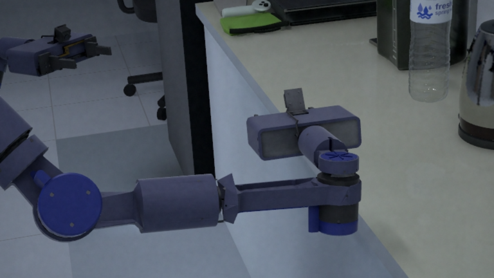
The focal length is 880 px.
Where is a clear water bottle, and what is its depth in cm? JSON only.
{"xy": [424, 32], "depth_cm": 185.8}
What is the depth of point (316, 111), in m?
1.30
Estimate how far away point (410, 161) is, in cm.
166.9
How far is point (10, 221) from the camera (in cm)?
308.0
